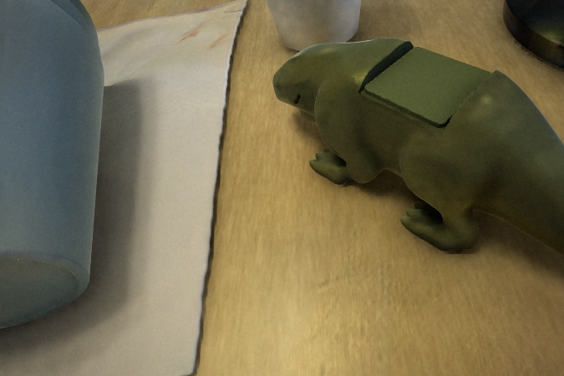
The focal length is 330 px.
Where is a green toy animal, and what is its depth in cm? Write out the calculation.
Position in the image: (349, 94)
Endpoints: (434, 246), (491, 72)
Size in pixels = √((491 - 434)² + (246 - 72)²) = 183 px
Actual size ≈ 6.3 cm
Distance from the camera = focal length × actual size / size in pixels = 330 × 6.3 / 183 = 11.4 cm
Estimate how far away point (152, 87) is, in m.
0.216
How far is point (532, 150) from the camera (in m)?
0.093
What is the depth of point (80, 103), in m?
0.145
